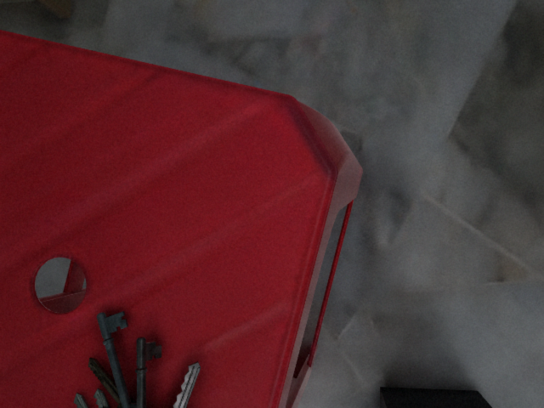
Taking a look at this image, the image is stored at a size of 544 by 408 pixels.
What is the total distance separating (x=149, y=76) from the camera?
24.9cm

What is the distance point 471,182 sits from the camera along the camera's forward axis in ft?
2.15

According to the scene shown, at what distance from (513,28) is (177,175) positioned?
626mm

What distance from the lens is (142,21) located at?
719 mm

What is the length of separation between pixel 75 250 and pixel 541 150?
648 millimetres

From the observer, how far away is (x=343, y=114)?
67.8 cm

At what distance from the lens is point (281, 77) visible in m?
0.69

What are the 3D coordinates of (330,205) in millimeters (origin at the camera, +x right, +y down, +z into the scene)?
(32, 1, 243)

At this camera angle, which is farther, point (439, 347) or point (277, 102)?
point (439, 347)

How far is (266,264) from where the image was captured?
0.24m

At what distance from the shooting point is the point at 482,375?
64.7cm

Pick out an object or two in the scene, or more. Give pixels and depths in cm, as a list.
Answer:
- keys (104, 326): 24.2 cm

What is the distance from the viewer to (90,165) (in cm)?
25.2

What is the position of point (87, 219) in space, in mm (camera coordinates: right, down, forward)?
(-105, 9, 251)

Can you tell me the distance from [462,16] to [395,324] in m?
0.47

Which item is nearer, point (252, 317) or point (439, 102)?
point (252, 317)

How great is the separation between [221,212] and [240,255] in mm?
25

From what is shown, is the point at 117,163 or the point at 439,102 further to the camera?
the point at 439,102
